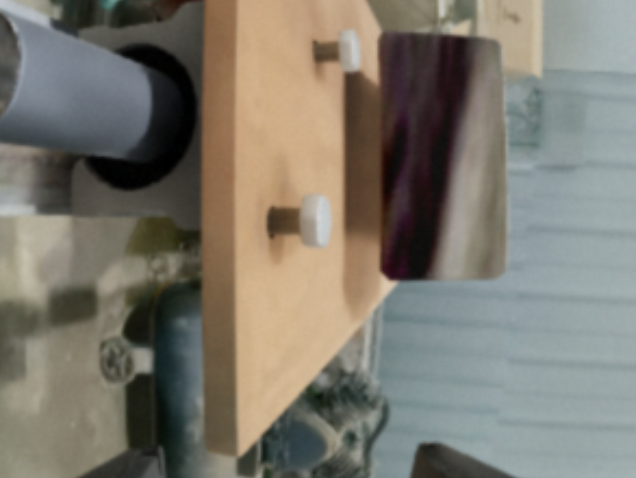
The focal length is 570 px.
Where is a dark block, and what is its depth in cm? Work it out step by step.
Position in the image: (424, 131)
Edges: (442, 35), (442, 279)
Apparent size = 279 - 35 = 244 px
Actual size ~ 7.8 cm
Depth = focal length * actual size / apparent size = 570 * 7.8 / 244 = 18.2 cm
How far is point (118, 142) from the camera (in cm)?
10.2
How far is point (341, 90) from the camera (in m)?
0.179
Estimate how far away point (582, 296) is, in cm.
150.9
